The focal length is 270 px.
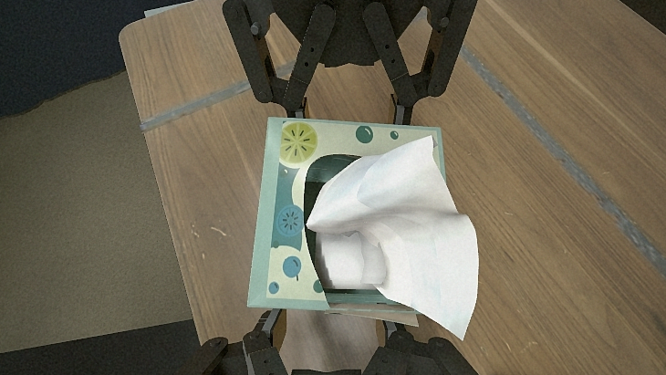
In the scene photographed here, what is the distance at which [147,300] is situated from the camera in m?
1.15

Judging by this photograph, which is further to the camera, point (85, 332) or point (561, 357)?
point (85, 332)

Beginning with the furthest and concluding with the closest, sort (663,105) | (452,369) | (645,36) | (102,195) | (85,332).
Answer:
1. (102,195)
2. (85,332)
3. (645,36)
4. (663,105)
5. (452,369)

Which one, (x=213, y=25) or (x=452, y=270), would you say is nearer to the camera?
(x=452, y=270)

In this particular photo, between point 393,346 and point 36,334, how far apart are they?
1675mm

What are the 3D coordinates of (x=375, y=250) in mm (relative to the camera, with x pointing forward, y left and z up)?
(163, -26, -38)

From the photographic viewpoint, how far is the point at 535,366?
25.6 centimetres

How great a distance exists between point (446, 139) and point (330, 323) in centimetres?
26.0

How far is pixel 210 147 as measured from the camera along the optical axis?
0.37 meters

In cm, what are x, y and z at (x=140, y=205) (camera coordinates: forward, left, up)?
(130.7, 90.5, -8.6)

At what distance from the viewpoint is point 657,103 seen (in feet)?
1.14

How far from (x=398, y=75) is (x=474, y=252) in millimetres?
111

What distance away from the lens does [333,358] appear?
270 mm

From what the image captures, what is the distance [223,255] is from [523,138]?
0.39 metres

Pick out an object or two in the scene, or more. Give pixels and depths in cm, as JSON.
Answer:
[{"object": "white tissue", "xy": [427, 243], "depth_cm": 13.2}]

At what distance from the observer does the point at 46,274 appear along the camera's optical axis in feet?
4.01

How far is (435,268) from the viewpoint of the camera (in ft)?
0.42

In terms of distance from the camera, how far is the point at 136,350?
503mm
